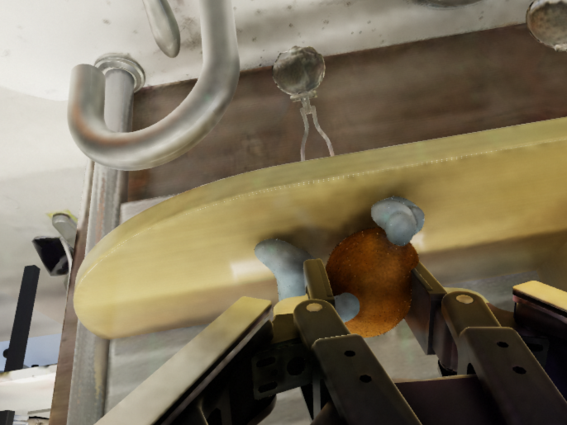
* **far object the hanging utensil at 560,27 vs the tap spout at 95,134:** the hanging utensil
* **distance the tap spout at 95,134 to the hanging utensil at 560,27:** 0.328 m
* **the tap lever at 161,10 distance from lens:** 0.285 m
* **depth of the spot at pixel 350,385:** 0.081 m
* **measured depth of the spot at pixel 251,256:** 0.183 m
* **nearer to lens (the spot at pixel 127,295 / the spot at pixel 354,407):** the spot at pixel 354,407
